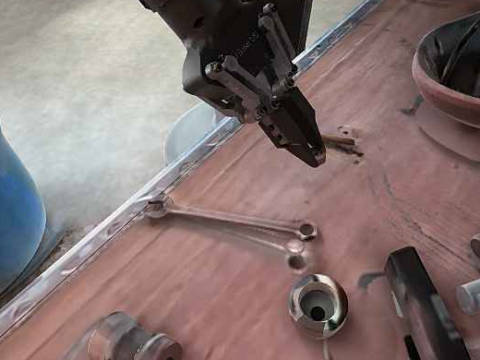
**How far should the jaws open to grab the shiny metal cup?**
1.5 inches

**What's the range from the camera to the shiny metal cup?**
9.9 inches

